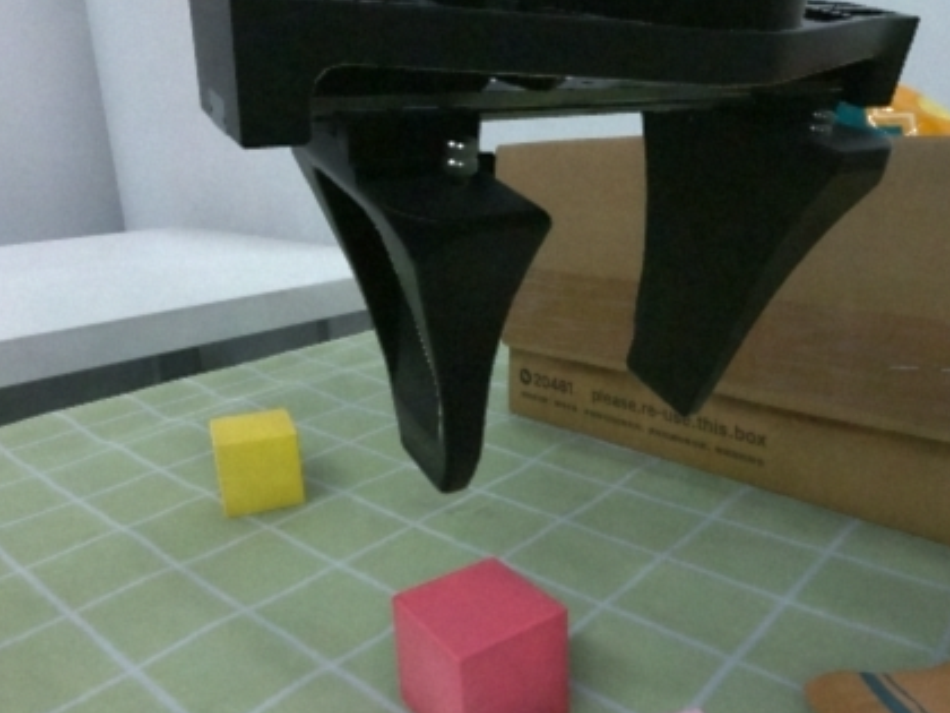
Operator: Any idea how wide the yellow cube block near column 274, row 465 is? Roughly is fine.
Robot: 3 centimetres wide.
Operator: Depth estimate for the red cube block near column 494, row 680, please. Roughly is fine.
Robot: Somewhere near 20 centimetres.
